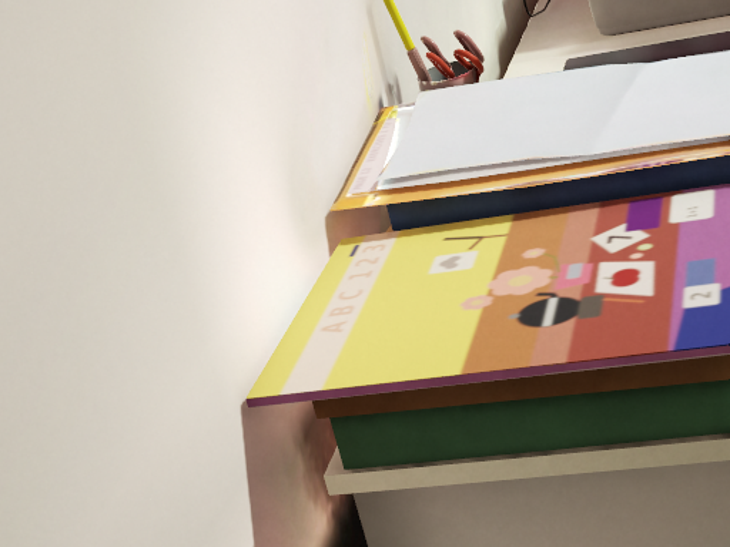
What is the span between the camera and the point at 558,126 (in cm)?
119.8

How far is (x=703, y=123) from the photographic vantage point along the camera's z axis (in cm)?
113.6

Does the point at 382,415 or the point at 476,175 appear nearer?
the point at 382,415

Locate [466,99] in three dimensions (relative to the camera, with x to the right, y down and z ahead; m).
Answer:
(0.087, -0.149, 1.308)

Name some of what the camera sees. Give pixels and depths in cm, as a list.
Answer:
- yellow pen [414, 57]: 137.3 cm
- white paper sheets [561, 108]: 123.2 cm
- paper sheet [454, 174]: 116.6 cm
- red scissors [458, 51]: 136.3 cm

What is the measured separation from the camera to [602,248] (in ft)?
3.424

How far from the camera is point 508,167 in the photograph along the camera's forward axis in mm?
1153

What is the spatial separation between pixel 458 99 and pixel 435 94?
0.031 m

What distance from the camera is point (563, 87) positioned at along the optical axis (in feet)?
4.196

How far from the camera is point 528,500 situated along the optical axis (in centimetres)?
103.9

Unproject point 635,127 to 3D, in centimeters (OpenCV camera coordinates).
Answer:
(20.5, -11.1, 116.1)

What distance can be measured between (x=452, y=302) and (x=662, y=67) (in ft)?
1.214

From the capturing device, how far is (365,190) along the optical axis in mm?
1187

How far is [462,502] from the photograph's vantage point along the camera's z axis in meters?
1.052

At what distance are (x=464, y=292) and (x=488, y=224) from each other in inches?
4.62

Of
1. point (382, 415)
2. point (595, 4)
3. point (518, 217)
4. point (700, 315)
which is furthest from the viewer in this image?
point (595, 4)

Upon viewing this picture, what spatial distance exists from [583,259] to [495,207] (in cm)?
13.2

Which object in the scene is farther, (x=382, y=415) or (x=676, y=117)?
(x=676, y=117)
